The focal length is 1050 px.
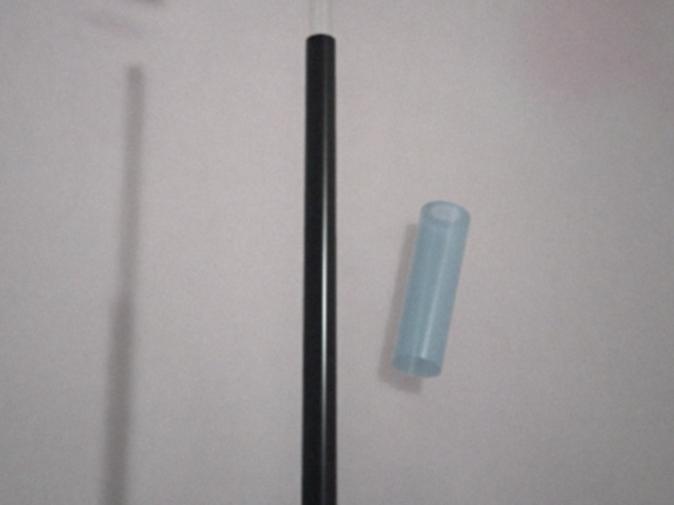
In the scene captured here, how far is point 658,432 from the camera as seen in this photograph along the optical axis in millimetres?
216

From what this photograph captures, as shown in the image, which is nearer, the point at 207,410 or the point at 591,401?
the point at 207,410

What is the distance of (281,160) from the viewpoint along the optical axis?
0.667ft

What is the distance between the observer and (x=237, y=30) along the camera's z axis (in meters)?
0.211

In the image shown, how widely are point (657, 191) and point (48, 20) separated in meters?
0.140

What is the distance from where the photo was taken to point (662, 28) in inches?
10.46

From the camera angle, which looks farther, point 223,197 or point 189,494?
point 223,197

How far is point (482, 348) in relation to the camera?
0.206 meters

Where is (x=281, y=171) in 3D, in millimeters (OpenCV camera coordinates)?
(-11, -16, 202)

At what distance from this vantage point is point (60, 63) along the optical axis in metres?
0.191

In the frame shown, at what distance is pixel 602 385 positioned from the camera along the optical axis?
21.5 centimetres

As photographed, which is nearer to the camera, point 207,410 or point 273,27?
point 207,410

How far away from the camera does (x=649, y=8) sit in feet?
0.875

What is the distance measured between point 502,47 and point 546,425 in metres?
0.088

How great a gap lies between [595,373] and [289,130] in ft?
0.260

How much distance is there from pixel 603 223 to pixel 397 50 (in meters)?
0.059

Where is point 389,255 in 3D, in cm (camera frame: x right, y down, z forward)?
(1.0, 0.1, 20.5)
